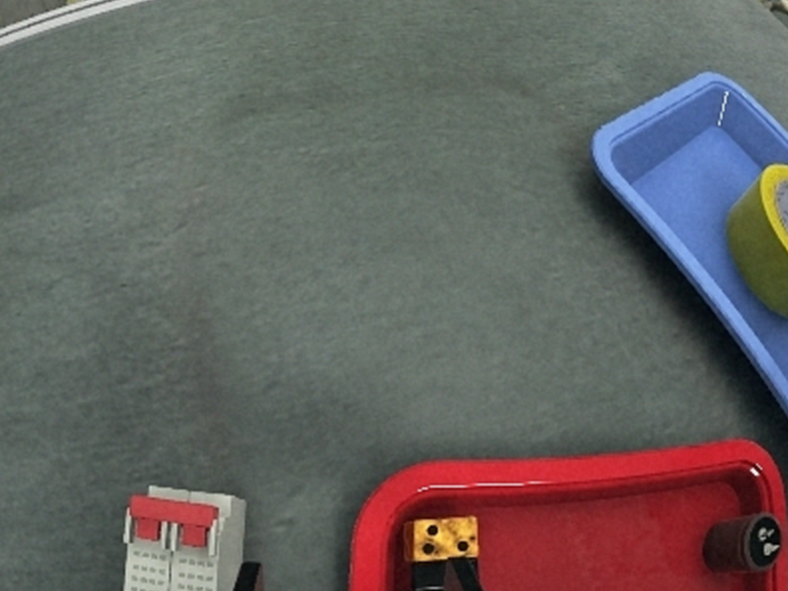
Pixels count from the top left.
1. Relative to the gripper's current aim, how far over and up or down is the yellow tape seen at column 765, row 229 in centimetres? Use signs: + is right and up.
(+29.1, +12.5)
2. To aim straight at the spot at pixel column 494, row 353, how far up or down in the gripper frame should the gripper travel in centimetres? Count up as positive.
+5.3
3. In the gripper's camera frame: up or down to point at the spot at pixel column 572, row 100?
up
4. Figure out the distance from the fingertips to the spot at pixel column 516, row 136. Answer in centimetres.
32.0
5. Where's the spot at pixel column 572, row 100 relative to the claw, left or right?
right
6. Should the end effector go left or right so it's aligned with the spot at pixel column 494, row 353?
right
7. What is the projected distance from the fingertips to the yellow tape seen at column 765, row 229 along the approach direction in centimetres?
11.5
